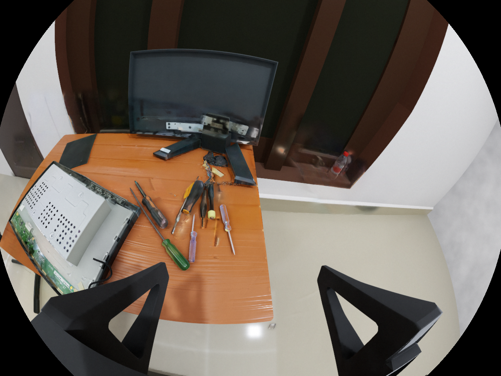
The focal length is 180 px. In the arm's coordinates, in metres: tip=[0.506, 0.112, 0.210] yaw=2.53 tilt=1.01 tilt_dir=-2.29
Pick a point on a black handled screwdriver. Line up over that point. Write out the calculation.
Black handled screwdriver: pixel (163, 223)
Spot straight below the gripper: (221, 300)
Offset right in the image ≈ -0.114 m
Offset up in the image ≈ 0.113 m
Image right, in the arm's axes = (cos(yaw), sin(yaw)) = (cos(2.53), sin(2.53)) = (-0.819, 0.574)
Image up, in the arm's axes = (-sin(yaw), cos(yaw)) = (-0.574, -0.819)
Move = offset right × image right + offset up × image up = -0.114 × (-0.819, 0.574) + 0.113 × (-0.574, -0.819) = (0.029, -0.158) m
Goal = tip + move = (0.506, 0.112) + (0.029, -0.158) = (0.535, -0.046) m
Length of the move = √(0.029² + (-0.158)²) = 0.161 m
Already lined up (within 0.02 m)? 0.161 ≥ 0.02, so no
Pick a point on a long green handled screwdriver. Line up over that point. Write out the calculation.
Long green handled screwdriver: pixel (171, 252)
Spot straight below the gripper: (221, 300)
Offset right in the image ≈ -0.087 m
Offset up in the image ≈ 0.065 m
Image right, in the arm's axes = (cos(yaw), sin(yaw)) = (cos(2.53), sin(2.53)) = (-0.819, 0.574)
Image up, in the arm's axes = (-sin(yaw), cos(yaw)) = (-0.574, -0.819)
Move = offset right × image right + offset up × image up = -0.087 × (-0.819, 0.574) + 0.065 × (-0.574, -0.819) = (0.034, -0.103) m
Goal = tip + move = (0.506, 0.112) + (0.034, -0.103) = (0.540, 0.009) m
Length of the move = √(0.034² + (-0.103)²) = 0.108 m
Already lined up (within 0.02 m)? 0.108 ≥ 0.02, so no
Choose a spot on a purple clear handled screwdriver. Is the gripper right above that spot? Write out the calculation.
Purple clear handled screwdriver: pixel (193, 247)
Spot straight below the gripper: (221, 300)
Offset right in the image ≈ -0.053 m
Offset up in the image ≈ 0.083 m
Image right, in the arm's axes = (cos(yaw), sin(yaw)) = (cos(2.53), sin(2.53)) = (-0.819, 0.574)
Image up, in the arm's axes = (-sin(yaw), cos(yaw)) = (-0.574, -0.819)
Move = offset right × image right + offset up × image up = -0.053 × (-0.819, 0.574) + 0.083 × (-0.574, -0.819) = (-0.004, -0.098) m
Goal = tip + move = (0.506, 0.112) + (-0.004, -0.098) = (0.502, 0.014) m
Length of the move = √((-0.004)² + (-0.098)²) = 0.098 m
Lined up (within 0.02 m)? 0.098 ≥ 0.02, so no
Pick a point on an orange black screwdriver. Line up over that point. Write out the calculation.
Orange black screwdriver: pixel (197, 185)
Spot straight below the gripper: (221, 300)
Offset right in the image ≈ -0.066 m
Offset up in the image ≈ 0.205 m
Image right, in the arm's axes = (cos(yaw), sin(yaw)) = (cos(2.53), sin(2.53)) = (-0.819, 0.574)
Image up, in the arm's axes = (-sin(yaw), cos(yaw)) = (-0.574, -0.819)
Move = offset right × image right + offset up × image up = -0.066 × (-0.819, 0.574) + 0.205 × (-0.574, -0.819) = (-0.064, -0.206) m
Goal = tip + move = (0.506, 0.112) + (-0.064, -0.206) = (0.442, -0.094) m
Length of the move = √((-0.064)² + (-0.206)²) = 0.216 m
Already lined up (within 0.02 m)? 0.216 ≥ 0.02, so no
